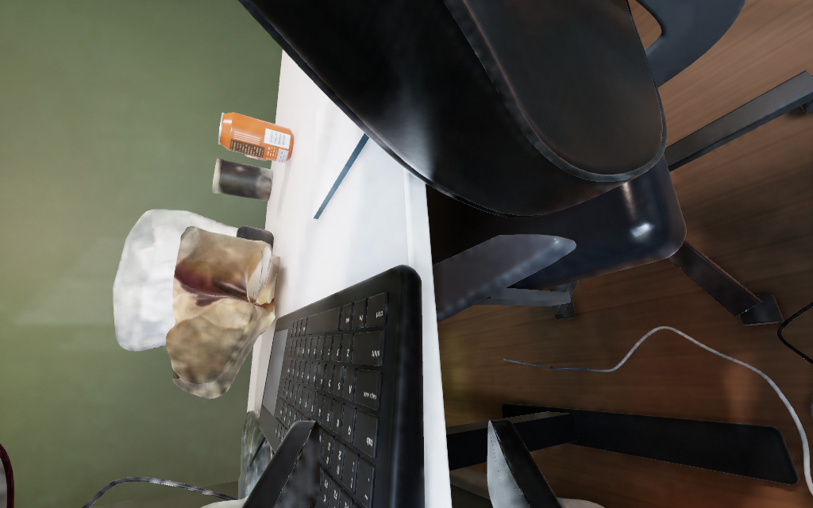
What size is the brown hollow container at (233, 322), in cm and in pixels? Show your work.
Actual size ≈ 22.7 cm
Edges: (211, 398), (232, 236)
Size in the image = √((232 - 211)² + (398 - 236)²) = 163 px
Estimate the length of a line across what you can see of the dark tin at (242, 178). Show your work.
Actual size ≈ 8.4 cm
Edges: (240, 196), (245, 164)
Size in the image = √((245 - 240)² + (196 - 164)²) = 32 px
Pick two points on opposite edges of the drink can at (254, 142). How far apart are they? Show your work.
Actual size ≈ 6.4 cm
Edges: (251, 155), (260, 119)
Size in the image = √((260 - 251)² + (155 - 119)²) = 37 px
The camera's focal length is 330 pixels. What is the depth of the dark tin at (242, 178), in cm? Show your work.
Distance = focal length × actual size / size in the image = 330 × 8.4 / 32 = 86.6 cm
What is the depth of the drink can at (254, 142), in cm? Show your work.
Distance = focal length × actual size / size in the image = 330 × 6.4 / 37 = 57.1 cm
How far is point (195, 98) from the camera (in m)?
1.58
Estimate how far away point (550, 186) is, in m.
0.21
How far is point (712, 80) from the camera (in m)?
0.68
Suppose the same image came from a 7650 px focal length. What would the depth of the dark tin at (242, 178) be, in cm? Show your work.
Distance = focal length × actual size / size in the image = 7650 × 8.4 / 32 = 2008.1 cm
